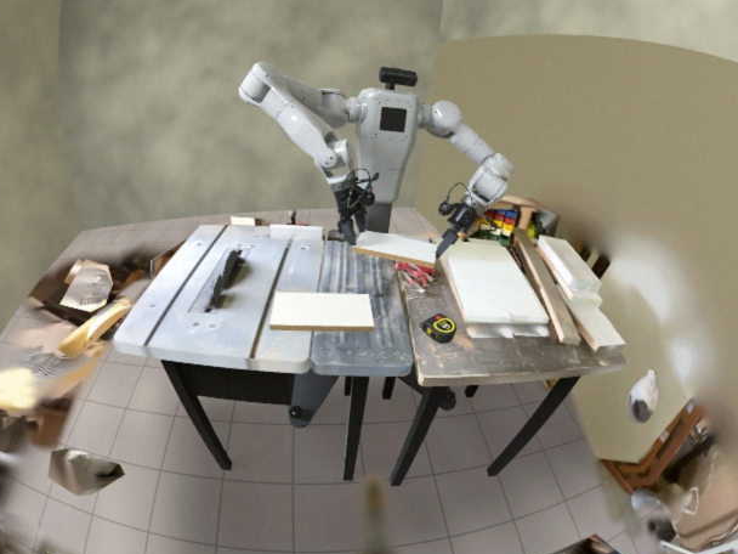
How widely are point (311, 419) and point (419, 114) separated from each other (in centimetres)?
133.0

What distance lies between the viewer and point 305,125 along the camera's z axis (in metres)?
0.76

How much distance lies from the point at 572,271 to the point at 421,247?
485 millimetres

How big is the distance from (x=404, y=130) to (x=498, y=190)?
399 mm

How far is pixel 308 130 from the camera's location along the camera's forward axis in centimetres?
76.8

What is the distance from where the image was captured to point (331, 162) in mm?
804

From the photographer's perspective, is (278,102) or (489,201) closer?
(278,102)

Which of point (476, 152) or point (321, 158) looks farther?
point (476, 152)

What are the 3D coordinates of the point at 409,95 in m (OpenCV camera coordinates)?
(0.137, -0.613, 0.969)

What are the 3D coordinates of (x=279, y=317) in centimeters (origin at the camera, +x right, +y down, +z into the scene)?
(-20.3, 9.2, 71.2)

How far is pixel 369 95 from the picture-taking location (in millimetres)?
952

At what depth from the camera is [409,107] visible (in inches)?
38.76

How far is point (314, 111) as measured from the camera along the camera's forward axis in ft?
3.05

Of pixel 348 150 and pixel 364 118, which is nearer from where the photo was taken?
pixel 348 150

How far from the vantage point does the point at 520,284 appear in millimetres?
885

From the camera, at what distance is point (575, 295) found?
0.82 m

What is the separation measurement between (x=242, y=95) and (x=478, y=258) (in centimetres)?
88.9
